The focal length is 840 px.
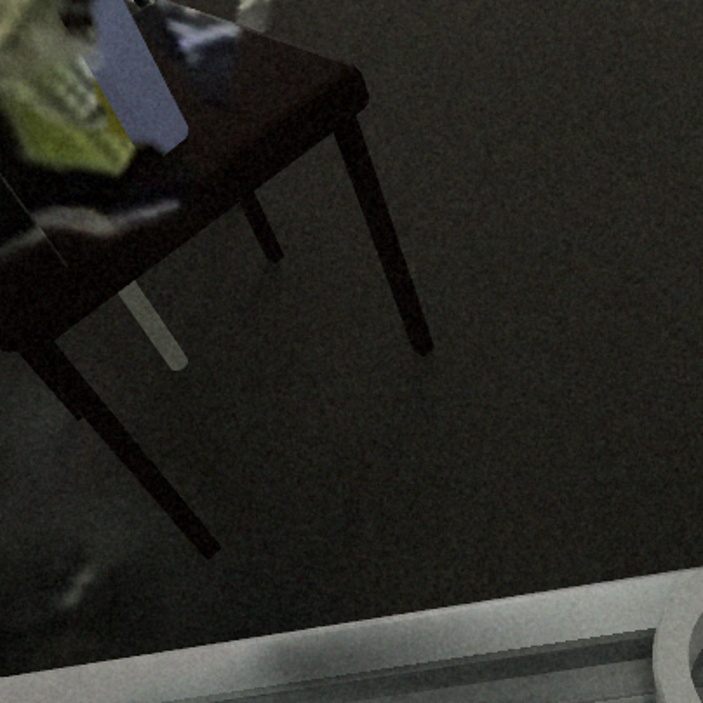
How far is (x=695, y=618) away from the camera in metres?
0.125

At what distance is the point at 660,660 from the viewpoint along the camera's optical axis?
0.402 ft

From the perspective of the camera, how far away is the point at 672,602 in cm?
12.7

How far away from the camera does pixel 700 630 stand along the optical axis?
0.129 meters

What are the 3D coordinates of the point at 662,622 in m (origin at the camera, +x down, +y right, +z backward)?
(0.040, 0.047, -0.126)

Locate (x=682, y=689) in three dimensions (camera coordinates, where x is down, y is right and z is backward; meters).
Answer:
(0.048, 0.047, -0.119)

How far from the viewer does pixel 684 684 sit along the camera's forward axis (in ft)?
0.392

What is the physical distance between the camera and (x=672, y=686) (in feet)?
0.393

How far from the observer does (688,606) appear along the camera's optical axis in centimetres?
12.6

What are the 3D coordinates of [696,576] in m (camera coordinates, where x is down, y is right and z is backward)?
(0.035, 0.053, -0.128)

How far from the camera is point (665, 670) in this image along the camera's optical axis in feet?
0.399

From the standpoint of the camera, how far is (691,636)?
12.4 cm
